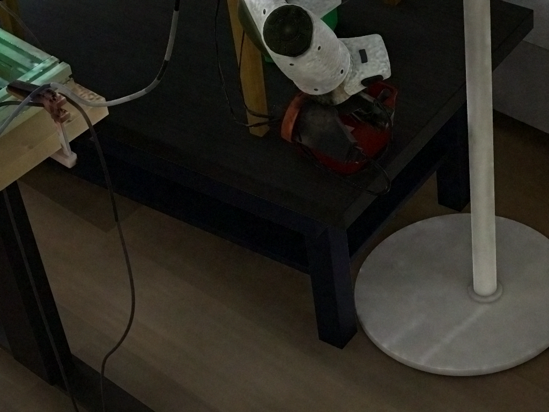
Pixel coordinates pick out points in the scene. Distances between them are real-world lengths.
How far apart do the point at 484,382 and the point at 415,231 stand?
37.3 cm

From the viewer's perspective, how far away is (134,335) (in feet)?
9.199

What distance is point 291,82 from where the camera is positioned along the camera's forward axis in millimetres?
2610

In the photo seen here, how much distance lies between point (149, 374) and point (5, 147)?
2.549ft

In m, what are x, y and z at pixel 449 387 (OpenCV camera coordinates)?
(0.292, 0.303, 2.627)

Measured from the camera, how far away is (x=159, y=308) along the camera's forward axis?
2.848m

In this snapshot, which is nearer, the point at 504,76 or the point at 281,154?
the point at 281,154

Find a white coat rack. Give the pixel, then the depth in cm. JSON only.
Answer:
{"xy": [476, 311], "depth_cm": 272.2}

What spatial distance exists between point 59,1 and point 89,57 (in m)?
0.195

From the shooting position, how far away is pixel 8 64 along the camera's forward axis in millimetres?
2179

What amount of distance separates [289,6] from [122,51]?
0.712 meters

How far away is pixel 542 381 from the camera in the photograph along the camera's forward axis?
2611 millimetres

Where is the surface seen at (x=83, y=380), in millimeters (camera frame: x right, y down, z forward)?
(-322, 294, 2650)

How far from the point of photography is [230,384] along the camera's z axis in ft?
8.827

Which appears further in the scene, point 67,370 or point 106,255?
point 106,255

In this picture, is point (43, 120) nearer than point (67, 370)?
Yes

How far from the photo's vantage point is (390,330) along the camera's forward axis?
8.905 ft

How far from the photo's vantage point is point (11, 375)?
2768 millimetres
